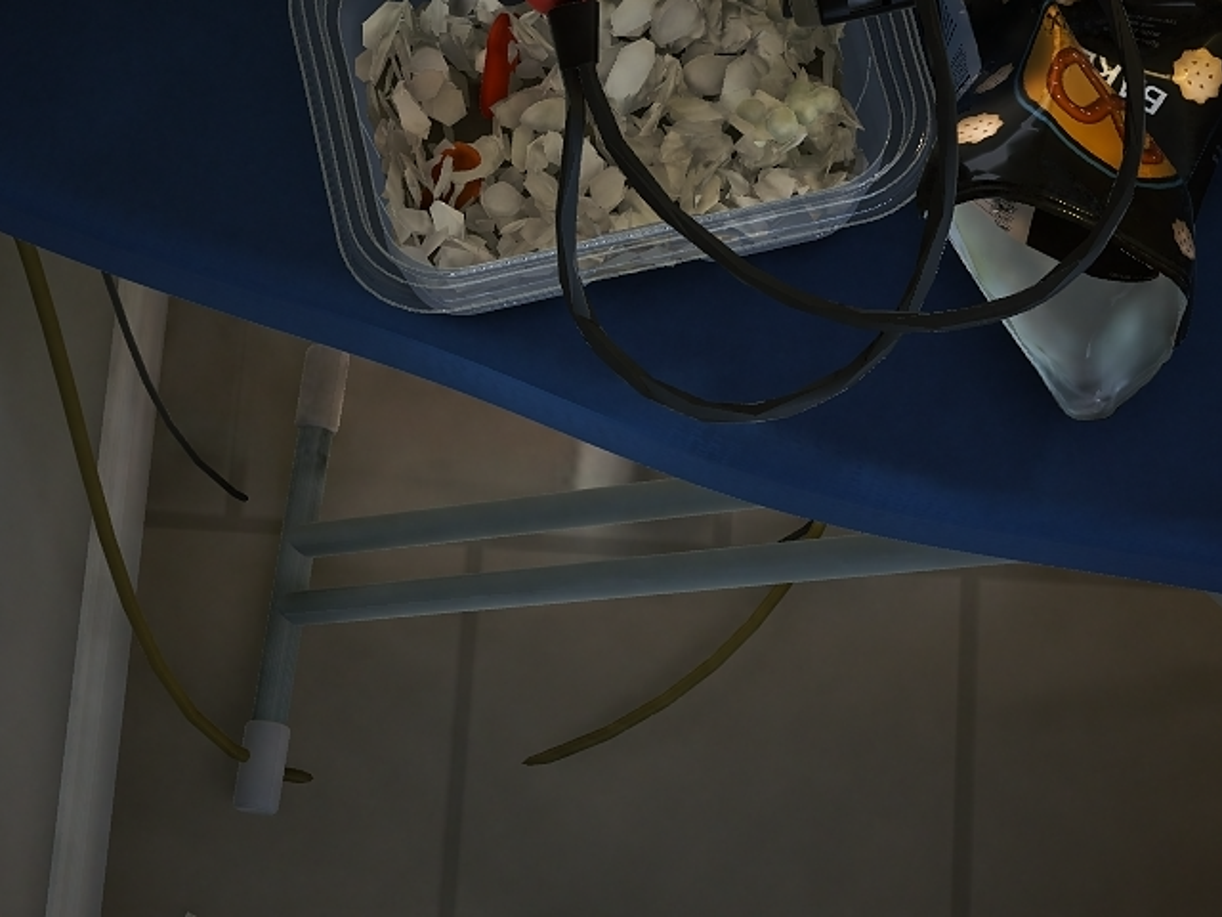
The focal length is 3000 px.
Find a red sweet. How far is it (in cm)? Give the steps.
Position in the image: (499, 63)
Edge pixels: (496, 102), (506, 13)
Apparent size = √((506 − 496)² + (102 − 13)²) = 90 px
Physical size ≈ 2.9 cm
Depth = focal length × physical size / apparent size = 3000 × 2.9 / 90 = 96.7 cm
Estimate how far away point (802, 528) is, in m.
1.878
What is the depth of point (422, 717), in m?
1.864
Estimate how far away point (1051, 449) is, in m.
0.947
